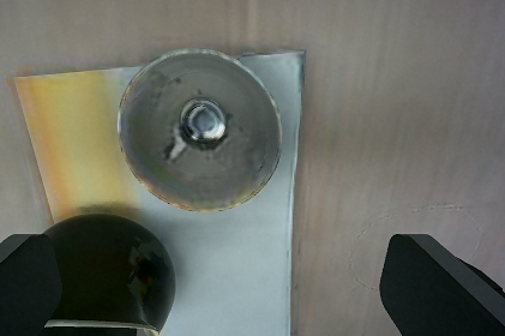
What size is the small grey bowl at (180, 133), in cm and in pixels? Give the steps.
Real size ≈ 7.3 cm
Edges: (117, 130), (282, 130)
Apparent size = 282 - 117 = 165 px
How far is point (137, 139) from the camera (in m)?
0.14
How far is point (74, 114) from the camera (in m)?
0.16
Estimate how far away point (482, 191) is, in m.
0.18
